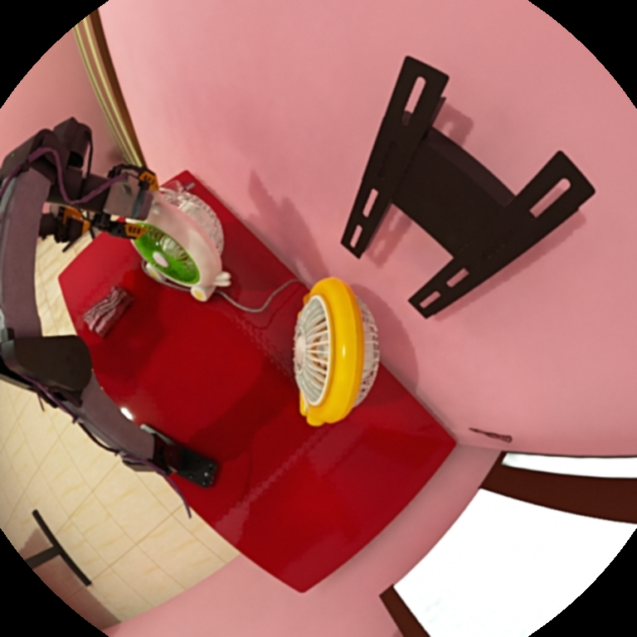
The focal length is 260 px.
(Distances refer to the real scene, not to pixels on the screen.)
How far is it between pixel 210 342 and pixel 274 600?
31.97 inches

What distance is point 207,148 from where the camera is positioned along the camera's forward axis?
0.54 m

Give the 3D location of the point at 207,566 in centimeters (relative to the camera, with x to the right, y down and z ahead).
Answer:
(-59.5, 133.1, 87.1)

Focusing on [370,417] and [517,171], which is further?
[370,417]

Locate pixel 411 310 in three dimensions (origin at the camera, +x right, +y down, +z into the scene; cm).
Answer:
(15.0, -1.3, 40.5)

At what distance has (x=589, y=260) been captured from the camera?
134 millimetres

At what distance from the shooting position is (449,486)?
0.48 meters

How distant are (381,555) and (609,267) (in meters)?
0.68

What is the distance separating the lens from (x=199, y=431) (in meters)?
0.50

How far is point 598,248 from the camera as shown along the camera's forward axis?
121 mm

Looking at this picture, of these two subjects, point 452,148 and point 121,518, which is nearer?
point 452,148

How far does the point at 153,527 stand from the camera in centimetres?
89.6

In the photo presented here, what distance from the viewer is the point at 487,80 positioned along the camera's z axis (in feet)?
0.35

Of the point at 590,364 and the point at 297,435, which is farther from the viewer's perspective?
the point at 297,435

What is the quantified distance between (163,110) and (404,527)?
137.4 cm

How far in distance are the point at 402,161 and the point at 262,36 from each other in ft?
0.89

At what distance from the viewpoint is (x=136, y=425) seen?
0.33 m
